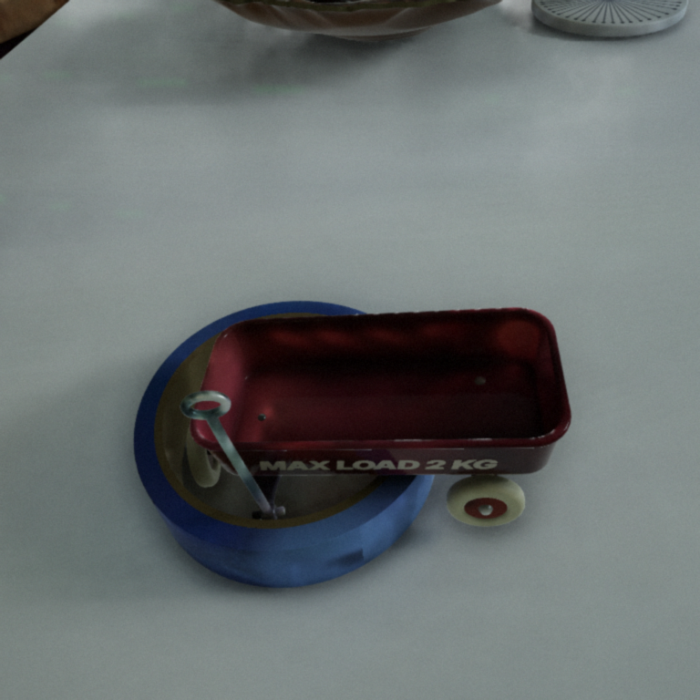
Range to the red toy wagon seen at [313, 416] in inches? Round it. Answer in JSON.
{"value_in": 8}
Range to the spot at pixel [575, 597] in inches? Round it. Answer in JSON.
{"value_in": 7}
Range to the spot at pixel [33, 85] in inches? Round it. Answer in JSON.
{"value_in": 17}
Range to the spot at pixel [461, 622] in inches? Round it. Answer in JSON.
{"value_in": 7}
